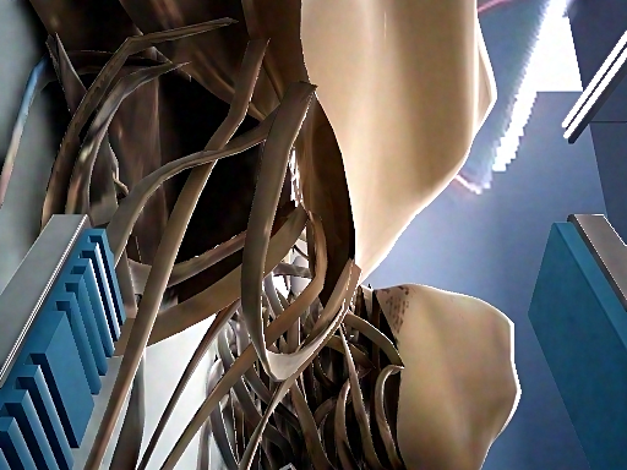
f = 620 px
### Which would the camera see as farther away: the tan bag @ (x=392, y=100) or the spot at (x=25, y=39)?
tan bag @ (x=392, y=100)

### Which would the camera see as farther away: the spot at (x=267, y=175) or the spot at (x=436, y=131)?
spot at (x=436, y=131)

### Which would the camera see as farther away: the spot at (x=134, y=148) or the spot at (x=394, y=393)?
spot at (x=394, y=393)

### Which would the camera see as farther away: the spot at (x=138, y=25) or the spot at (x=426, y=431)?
spot at (x=426, y=431)

